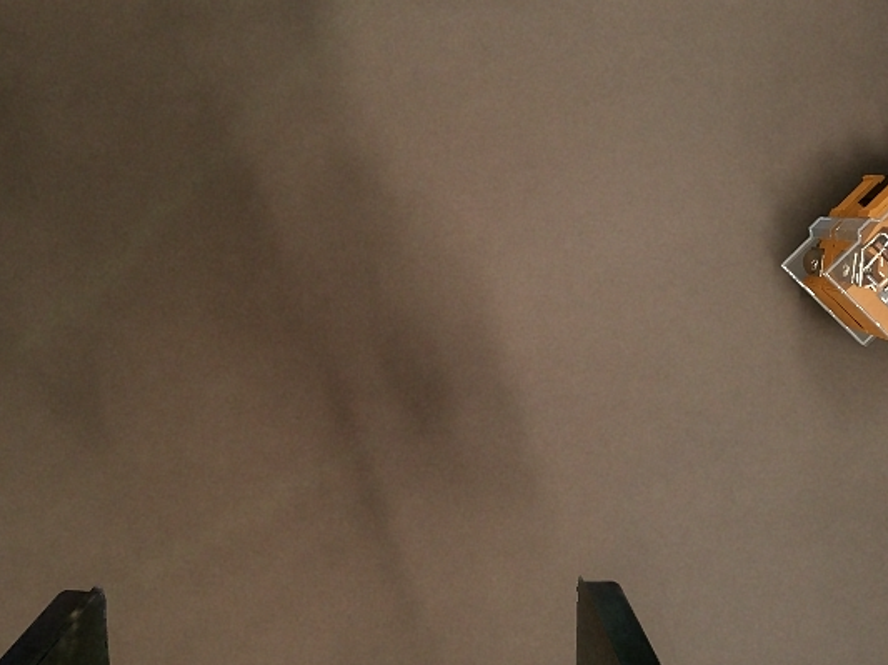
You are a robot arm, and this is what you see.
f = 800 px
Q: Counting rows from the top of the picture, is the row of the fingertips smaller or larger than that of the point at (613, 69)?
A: larger
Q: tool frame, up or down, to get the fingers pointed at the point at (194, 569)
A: down
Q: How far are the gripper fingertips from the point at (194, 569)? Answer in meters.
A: 0.081
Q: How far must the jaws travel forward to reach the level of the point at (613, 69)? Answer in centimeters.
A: 6.7
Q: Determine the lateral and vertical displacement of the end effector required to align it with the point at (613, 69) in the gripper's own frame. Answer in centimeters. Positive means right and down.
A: 6.4, -11.5
